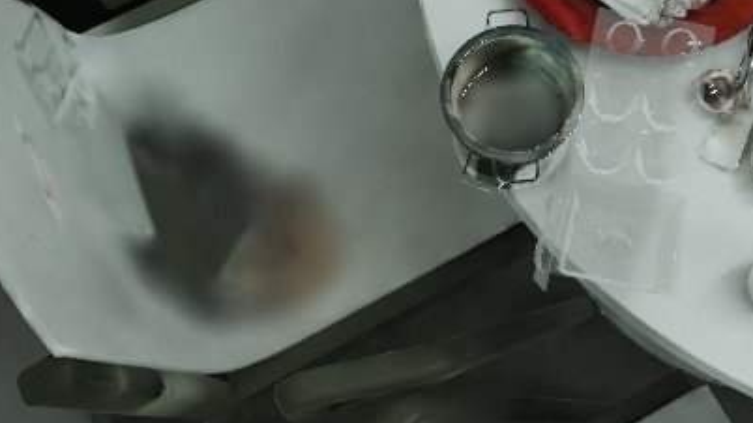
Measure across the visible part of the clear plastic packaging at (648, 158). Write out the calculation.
True size ~ 9.3 cm
Edge pixels: (571, 148), (692, 165)
Size in pixels = sqrt((692 - 571)**2 + (165 - 148)**2) = 122 px
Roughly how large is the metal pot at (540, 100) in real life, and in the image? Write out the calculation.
True size ~ 10.5 cm
Edge pixels: (457, 50), (565, 141)
Size in pixels = sqrt((565 - 457)**2 + (141 - 50)**2) = 141 px
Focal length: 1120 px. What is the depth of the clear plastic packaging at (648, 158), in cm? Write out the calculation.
Depth = focal length * true size / size in pixels = 1120 * 9.3 / 122 = 85.4 cm
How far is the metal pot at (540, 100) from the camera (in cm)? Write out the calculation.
Depth = focal length * true size / size in pixels = 1120 * 10.5 / 141 = 83.4 cm
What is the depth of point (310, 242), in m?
1.159
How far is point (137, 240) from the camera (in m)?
1.104
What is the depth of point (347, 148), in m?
1.198
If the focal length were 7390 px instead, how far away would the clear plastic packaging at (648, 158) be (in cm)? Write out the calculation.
Depth = focal length * true size / size in pixels = 7390 * 9.3 / 122 = 563.3 cm
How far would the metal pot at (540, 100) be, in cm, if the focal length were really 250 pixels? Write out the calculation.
Depth = focal length * true size / size in pixels = 250 * 10.5 / 141 = 18.6 cm
